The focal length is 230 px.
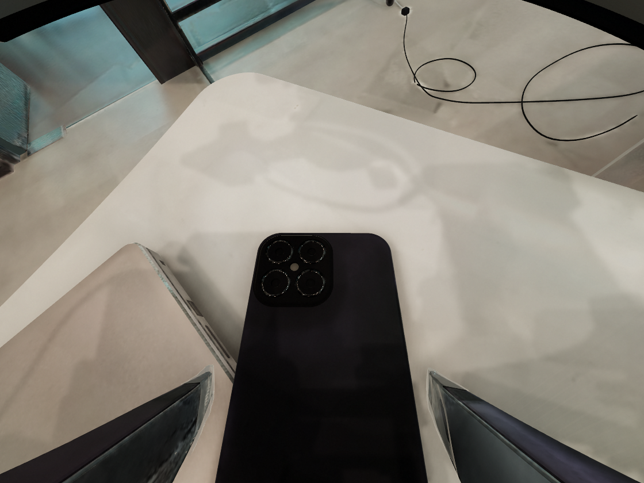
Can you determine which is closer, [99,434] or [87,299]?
[99,434]

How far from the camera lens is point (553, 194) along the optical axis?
14.0 centimetres

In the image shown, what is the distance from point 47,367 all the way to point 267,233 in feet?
0.463

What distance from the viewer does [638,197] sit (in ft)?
0.429

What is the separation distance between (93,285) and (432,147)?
0.813 feet

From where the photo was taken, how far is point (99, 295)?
14.0 centimetres

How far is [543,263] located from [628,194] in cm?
7.3

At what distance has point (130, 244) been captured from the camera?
0.152m

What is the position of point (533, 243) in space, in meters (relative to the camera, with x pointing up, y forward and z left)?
(-0.001, 0.130, -0.126)

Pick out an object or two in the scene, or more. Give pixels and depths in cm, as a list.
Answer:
- black phone (343, 457): 8.3 cm

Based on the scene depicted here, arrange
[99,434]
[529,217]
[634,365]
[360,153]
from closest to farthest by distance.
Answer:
[99,434]
[634,365]
[529,217]
[360,153]

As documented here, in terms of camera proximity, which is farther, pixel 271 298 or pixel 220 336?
pixel 220 336

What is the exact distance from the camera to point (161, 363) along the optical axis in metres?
0.116

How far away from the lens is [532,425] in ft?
0.321

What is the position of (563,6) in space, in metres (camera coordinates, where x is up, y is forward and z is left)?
(0.011, 0.010, -0.011)

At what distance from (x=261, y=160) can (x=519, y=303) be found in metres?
0.204

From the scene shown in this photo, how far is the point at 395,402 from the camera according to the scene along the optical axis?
0.092 meters

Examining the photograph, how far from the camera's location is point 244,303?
0.478ft
